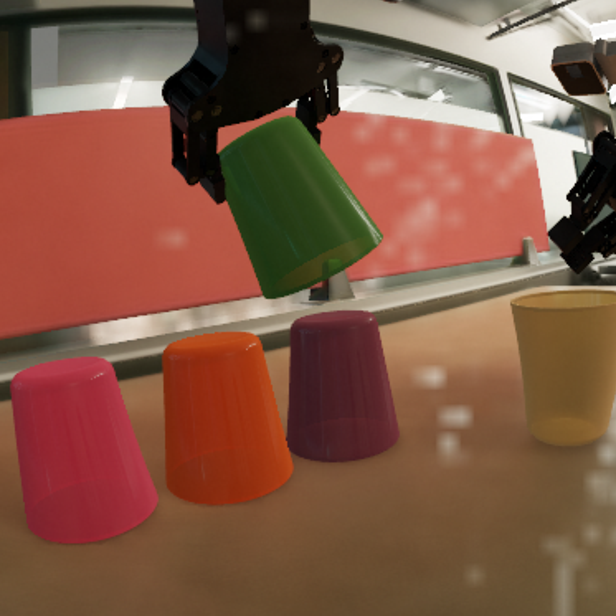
From the camera's point of view, which is nearer: the pink plastic cup located at <71, 445> or pixel <331, 109>?
the pink plastic cup located at <71, 445>

How far into the scene is the yellow plastic cup located at <573, 375>, counting from the camera? (Unit: mm)
224 mm

Quick sanity check: the purple plastic cup located at <336, 421> more than 100 mm out from the camera? True or false?
true

What's the z-distance of the orange plastic cup located at <236, 445> from the camera? (Unit: mm)
228 mm

Depth estimate for pixel <580, 245>, please. (Unit: mm)
278 mm

From where this photo was taken, how far away is pixel <299, 33>? (Unit: mm)
177 mm

